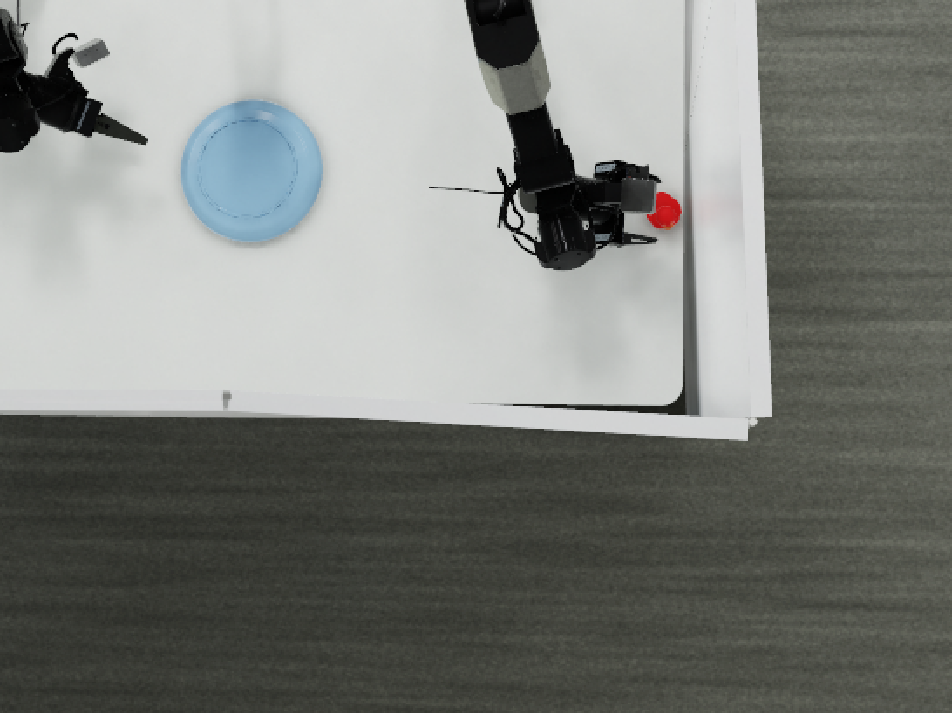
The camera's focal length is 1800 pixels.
- 0.28 m of clearance, enough for the blue plate at (243, 183)?
- yes
